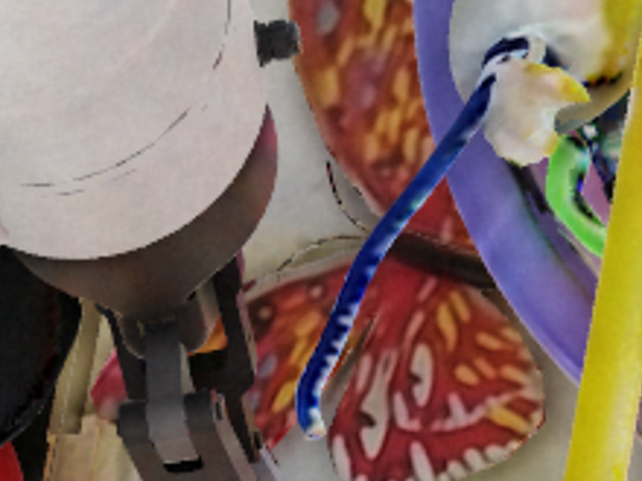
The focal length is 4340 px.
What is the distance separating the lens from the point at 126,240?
1.038 metres

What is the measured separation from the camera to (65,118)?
98.3 cm

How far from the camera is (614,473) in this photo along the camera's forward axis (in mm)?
1073

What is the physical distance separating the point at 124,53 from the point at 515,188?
0.196 metres

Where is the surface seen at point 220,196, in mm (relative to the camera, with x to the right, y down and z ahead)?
(-25, -11, 1061)

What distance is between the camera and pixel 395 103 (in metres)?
1.264

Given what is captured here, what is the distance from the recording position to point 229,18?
39.85 inches

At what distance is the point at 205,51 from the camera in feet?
3.285

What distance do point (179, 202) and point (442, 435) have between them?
209 mm

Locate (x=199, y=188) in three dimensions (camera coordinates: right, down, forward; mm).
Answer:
(-29, -12, 1034)

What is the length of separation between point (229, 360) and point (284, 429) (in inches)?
4.27

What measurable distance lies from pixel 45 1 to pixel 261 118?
0.422 ft

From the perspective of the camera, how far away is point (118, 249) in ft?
3.417

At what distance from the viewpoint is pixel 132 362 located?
113.2cm

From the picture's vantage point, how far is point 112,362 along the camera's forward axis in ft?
4.127

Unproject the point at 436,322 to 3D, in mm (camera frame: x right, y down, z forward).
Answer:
(33, 23, 1232)
